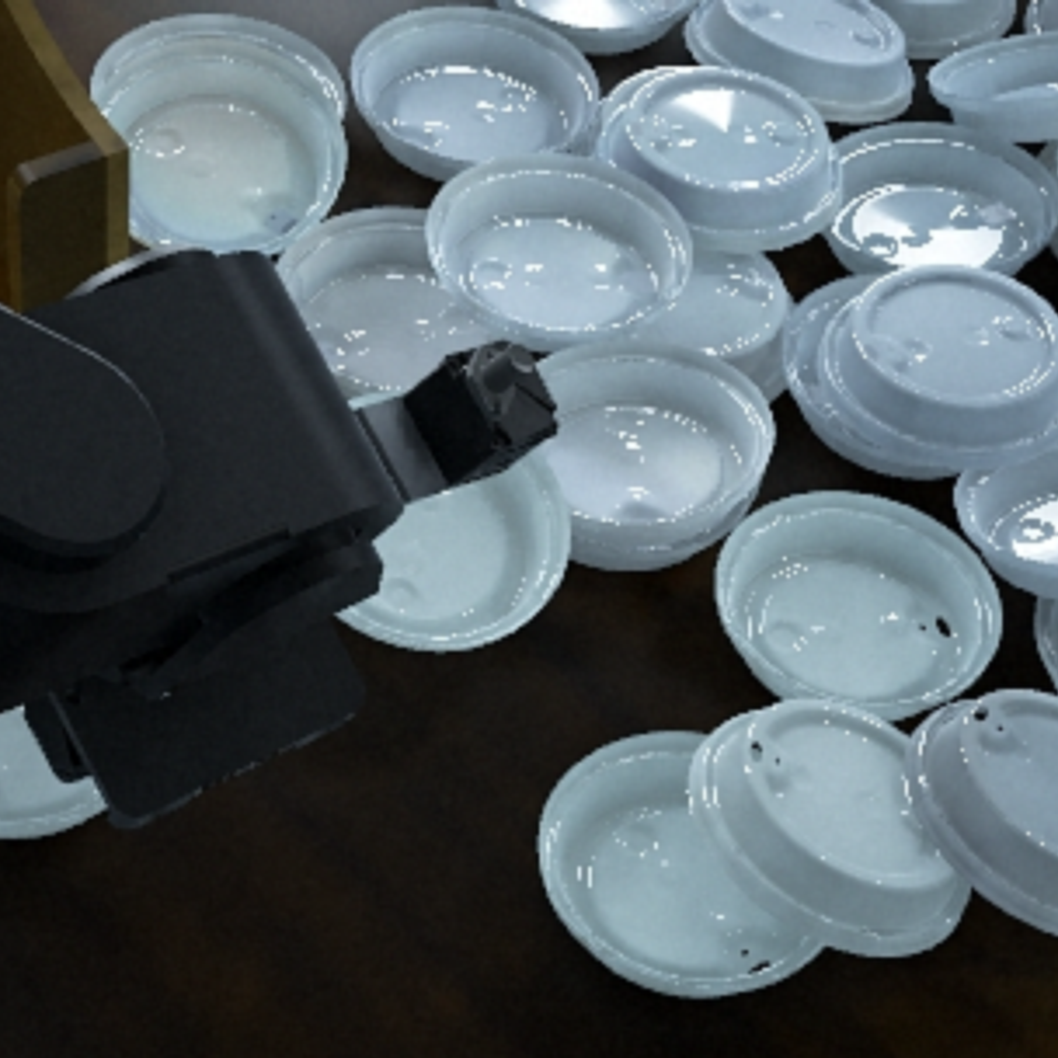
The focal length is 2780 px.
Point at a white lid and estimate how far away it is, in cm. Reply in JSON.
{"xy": [534, 224], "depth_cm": 96.2}
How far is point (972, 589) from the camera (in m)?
0.881
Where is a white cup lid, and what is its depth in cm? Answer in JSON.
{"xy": [847, 857], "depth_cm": 78.4}
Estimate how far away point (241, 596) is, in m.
0.535
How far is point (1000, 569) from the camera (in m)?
0.883
